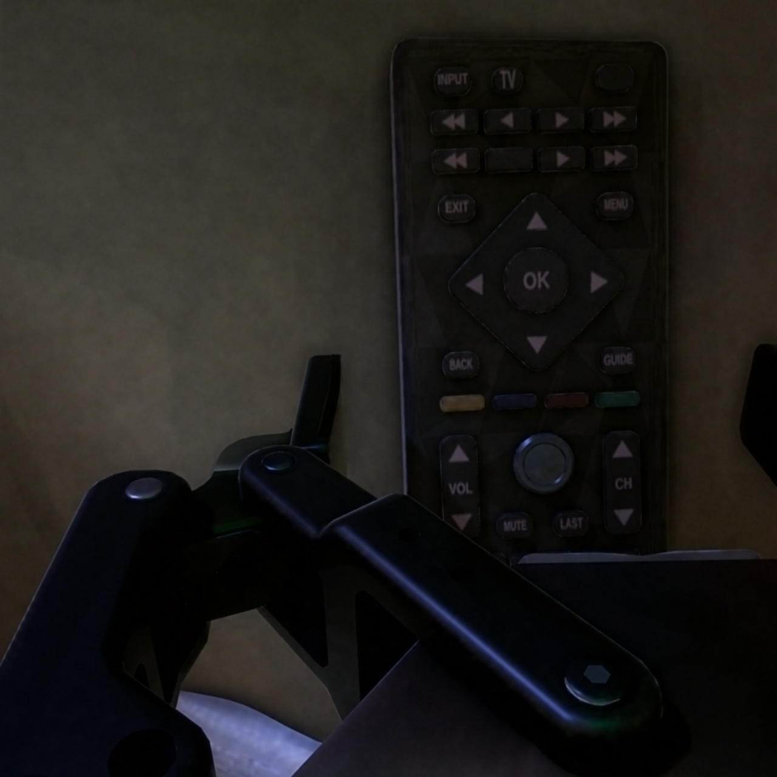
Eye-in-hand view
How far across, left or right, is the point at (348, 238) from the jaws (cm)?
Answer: 4.0 centimetres left
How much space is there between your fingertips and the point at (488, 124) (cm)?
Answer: approx. 5.1 centimetres
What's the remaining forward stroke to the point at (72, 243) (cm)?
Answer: approx. 2.4 centimetres
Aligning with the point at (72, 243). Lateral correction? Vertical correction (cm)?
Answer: 10.3 centimetres left and 2.0 centimetres up
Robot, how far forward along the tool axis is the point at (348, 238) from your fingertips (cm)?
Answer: approx. 2.0 centimetres
